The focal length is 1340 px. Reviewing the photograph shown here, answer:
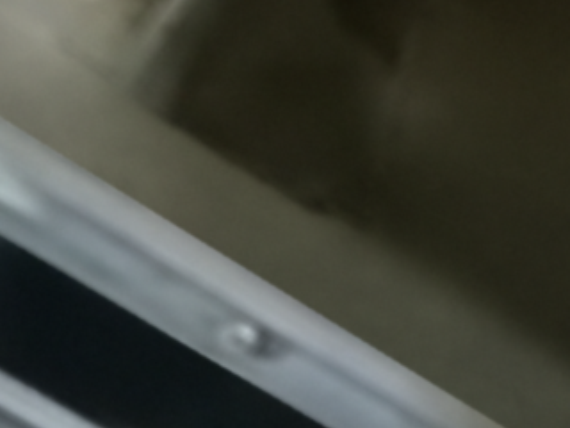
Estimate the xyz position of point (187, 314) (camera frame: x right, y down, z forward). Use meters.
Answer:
(-0.016, 0.017, 0.226)

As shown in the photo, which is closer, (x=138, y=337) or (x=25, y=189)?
(x=25, y=189)

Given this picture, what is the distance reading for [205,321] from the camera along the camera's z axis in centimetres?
22.6

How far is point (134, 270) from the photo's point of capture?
8.76 inches

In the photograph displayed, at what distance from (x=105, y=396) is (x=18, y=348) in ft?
0.06

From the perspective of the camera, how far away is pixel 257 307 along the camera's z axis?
22.7cm

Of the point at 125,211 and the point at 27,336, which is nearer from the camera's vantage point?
the point at 125,211

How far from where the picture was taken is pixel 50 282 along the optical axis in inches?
9.34

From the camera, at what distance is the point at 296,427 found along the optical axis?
249mm

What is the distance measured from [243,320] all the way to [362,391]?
0.081 feet

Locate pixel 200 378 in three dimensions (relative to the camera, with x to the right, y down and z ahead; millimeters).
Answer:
(-15, 30, 245)

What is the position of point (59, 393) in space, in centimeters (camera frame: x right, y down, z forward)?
(-4.1, 3.3, 25.1)

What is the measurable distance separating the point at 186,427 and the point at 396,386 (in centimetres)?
4.3

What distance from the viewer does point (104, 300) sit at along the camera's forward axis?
238 mm

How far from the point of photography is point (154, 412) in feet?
0.82

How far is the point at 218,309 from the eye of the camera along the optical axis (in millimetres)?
226

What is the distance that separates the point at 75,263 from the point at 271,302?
0.109ft

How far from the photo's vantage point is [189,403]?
0.25m

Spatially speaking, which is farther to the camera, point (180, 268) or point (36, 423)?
point (36, 423)
